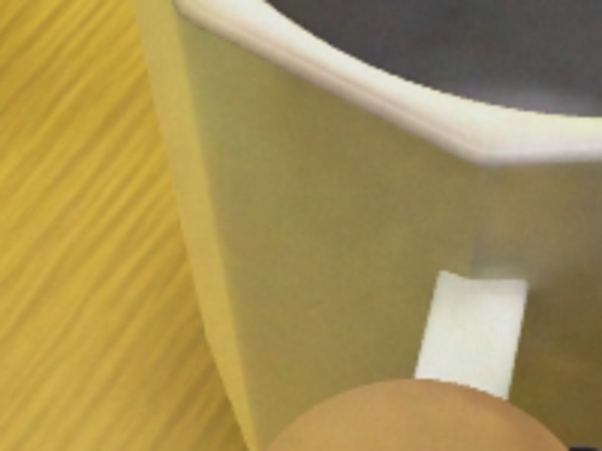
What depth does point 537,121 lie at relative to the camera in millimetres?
104

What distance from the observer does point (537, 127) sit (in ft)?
0.339

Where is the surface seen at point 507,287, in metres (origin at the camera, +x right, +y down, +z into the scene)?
(0.016, 0.005, 0.116)

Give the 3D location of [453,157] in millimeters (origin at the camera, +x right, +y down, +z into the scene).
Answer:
(11, -5, 103)

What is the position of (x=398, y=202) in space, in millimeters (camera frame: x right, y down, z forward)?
(8, -2, 113)

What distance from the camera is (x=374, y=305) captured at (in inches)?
5.12

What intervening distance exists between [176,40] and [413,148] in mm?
24

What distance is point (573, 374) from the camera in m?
0.132

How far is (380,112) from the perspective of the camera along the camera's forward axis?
0.105m

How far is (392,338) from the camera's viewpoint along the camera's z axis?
0.133m

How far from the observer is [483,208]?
10.7cm

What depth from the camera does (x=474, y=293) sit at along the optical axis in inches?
4.55

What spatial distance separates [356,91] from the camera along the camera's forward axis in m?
0.105
